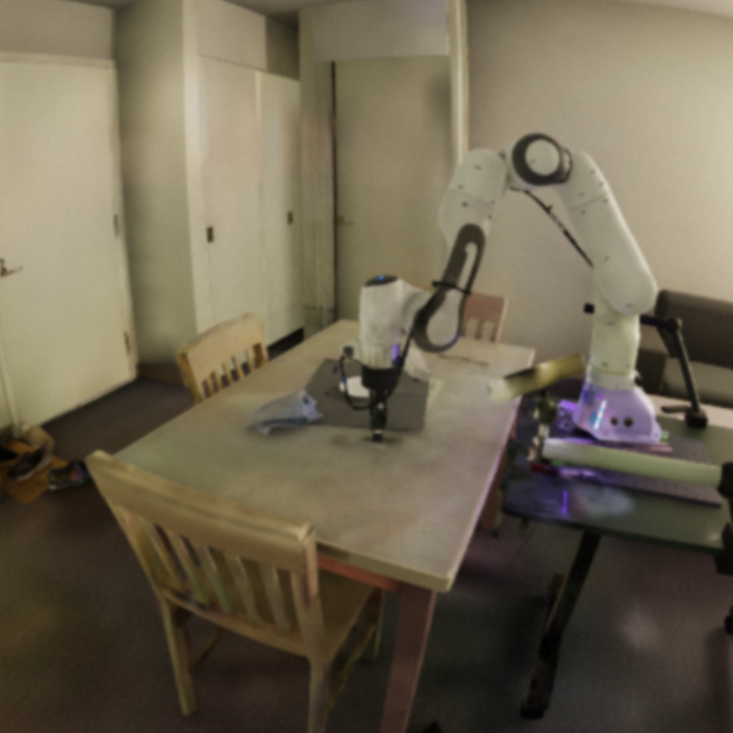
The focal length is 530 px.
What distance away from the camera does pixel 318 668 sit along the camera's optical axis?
913mm

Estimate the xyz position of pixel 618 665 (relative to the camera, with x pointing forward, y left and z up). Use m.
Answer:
(1.369, -0.825, -0.934)

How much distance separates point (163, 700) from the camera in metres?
1.21

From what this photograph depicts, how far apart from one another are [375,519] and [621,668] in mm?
1138

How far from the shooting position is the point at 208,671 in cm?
133.3

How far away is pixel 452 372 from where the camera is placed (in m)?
1.59

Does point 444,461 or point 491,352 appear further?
point 491,352

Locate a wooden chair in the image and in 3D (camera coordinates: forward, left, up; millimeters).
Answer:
[216, 342], at (1493, 435, 71)

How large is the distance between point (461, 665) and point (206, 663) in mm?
767

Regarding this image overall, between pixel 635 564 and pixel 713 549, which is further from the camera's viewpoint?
pixel 635 564

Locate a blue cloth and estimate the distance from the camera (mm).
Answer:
[298,402], 1253 mm

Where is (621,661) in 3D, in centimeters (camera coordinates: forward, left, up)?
(138.0, -84.1, -93.0)

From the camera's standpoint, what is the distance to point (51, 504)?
78.48 inches

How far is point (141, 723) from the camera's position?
44.12 inches

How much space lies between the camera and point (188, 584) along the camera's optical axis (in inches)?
43.71

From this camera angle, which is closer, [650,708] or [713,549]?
[713,549]

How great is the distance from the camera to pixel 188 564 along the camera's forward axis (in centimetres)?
87.3

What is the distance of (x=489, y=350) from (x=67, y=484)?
1922 mm

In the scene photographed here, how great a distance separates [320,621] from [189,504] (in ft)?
1.10
